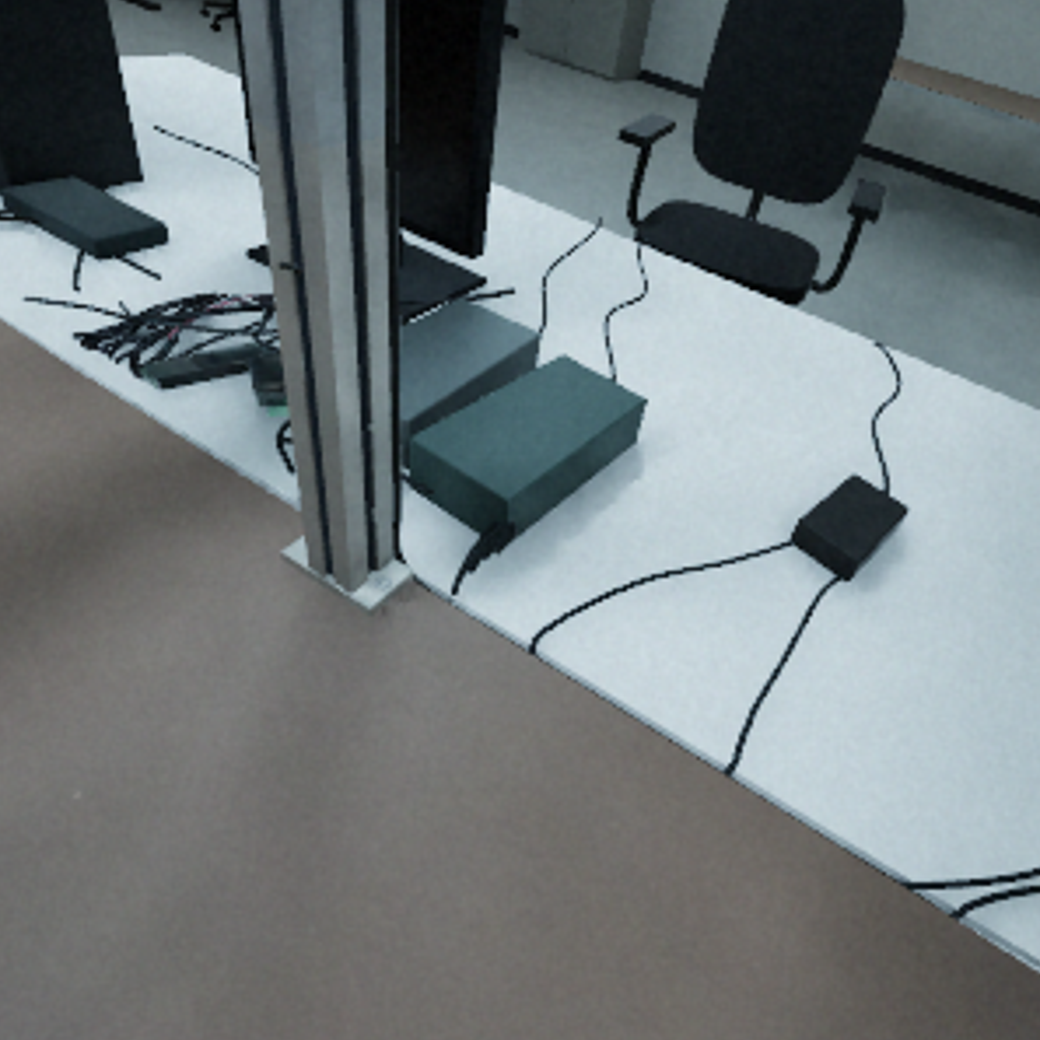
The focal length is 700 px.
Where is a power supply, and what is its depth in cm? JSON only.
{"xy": [523, 470], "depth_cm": 54.3}
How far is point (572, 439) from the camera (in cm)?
58.7
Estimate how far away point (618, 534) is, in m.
0.59
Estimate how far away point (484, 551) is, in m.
0.52
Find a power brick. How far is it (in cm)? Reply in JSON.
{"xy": [842, 541], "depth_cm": 59.4}
